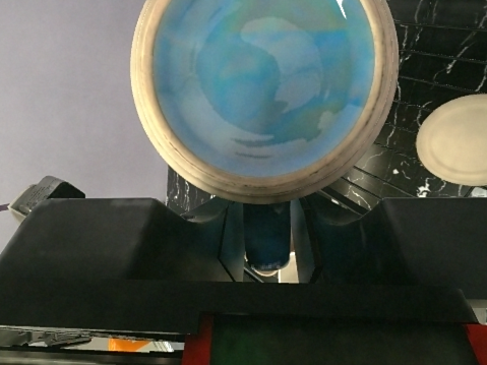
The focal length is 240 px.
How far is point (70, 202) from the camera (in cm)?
3.7
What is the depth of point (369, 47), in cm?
6.8
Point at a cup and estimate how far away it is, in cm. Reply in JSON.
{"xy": [452, 143], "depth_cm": 18.0}
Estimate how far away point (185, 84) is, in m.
0.075
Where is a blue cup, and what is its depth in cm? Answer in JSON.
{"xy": [233, 26], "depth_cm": 7.3}
